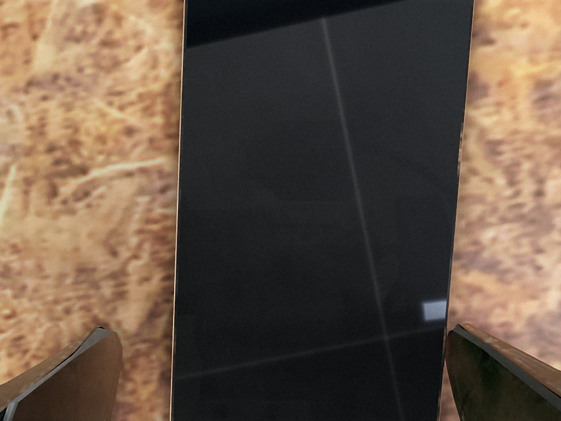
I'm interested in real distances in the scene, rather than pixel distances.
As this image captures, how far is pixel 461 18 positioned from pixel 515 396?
0.087 metres

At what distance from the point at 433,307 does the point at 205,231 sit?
6.1 cm

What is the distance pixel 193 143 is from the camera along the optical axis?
13.9 cm

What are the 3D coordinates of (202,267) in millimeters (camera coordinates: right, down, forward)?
(-20, 15, 142)

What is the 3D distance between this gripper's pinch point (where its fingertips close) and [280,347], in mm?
7

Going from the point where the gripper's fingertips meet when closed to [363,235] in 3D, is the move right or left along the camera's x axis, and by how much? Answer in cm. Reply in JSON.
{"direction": "right", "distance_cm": 2.1}

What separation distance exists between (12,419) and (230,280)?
6.4 cm

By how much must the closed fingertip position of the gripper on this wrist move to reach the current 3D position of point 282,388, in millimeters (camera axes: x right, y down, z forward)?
(1, 18, 4)

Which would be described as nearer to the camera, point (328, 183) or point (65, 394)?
point (65, 394)

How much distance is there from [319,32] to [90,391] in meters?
0.099

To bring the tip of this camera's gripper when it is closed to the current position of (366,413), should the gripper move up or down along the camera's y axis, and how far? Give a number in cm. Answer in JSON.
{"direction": "down", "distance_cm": 2.4}

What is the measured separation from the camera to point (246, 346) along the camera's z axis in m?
0.144

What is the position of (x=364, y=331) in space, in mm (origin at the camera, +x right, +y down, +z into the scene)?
(22, 31, 143)

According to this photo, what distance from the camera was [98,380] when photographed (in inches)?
5.10

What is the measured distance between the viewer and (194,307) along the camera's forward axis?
0.469ft

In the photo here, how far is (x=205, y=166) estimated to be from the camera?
139 mm

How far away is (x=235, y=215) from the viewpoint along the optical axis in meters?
0.140

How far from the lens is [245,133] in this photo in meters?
0.138

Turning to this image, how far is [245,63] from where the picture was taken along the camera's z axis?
0.137m

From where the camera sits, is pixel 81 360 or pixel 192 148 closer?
pixel 81 360

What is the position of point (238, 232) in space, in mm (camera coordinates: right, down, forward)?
(-11, 5, 141)

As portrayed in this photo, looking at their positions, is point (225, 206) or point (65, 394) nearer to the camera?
point (65, 394)

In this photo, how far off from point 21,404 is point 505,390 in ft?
0.292

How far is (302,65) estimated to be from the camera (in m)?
0.137
